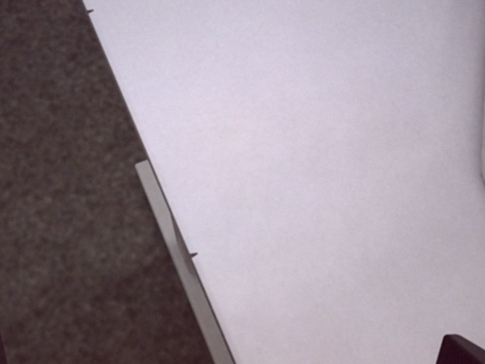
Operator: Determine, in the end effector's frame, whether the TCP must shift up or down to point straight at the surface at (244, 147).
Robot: In the tool frame, pointing straight at the surface at (244, 147) requires the gripper to move down.
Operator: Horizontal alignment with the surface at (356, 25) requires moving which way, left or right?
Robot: Relative to the end effector, the surface at (356, 25) falls on the right.
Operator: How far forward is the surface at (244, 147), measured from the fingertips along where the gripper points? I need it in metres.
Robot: The approach-axis offset between the TCP and the surface at (244, 147) is 0.139 metres.
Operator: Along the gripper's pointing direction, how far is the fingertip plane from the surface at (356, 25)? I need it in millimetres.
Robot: Looking down the gripper's axis, the fingertips are behind the surface at (356, 25) by 186 millimetres.
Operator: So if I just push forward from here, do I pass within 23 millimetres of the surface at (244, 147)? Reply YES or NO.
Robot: YES
